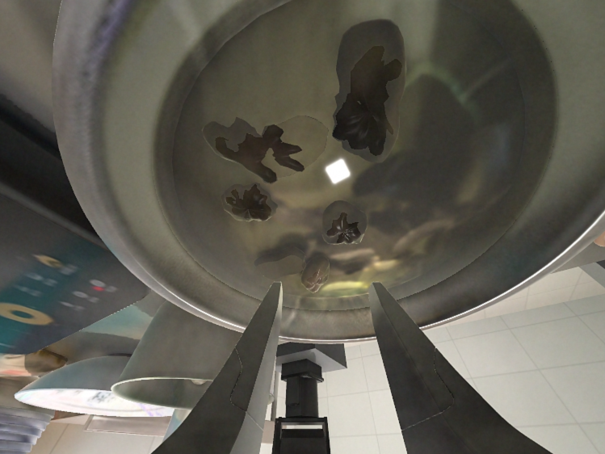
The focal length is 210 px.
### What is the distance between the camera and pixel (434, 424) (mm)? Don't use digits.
sixty millimetres

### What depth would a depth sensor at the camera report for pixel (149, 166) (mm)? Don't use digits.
ninety-four millimetres

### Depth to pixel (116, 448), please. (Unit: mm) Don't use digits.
one thousand ninety-two millimetres

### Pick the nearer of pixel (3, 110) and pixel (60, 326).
pixel (3, 110)

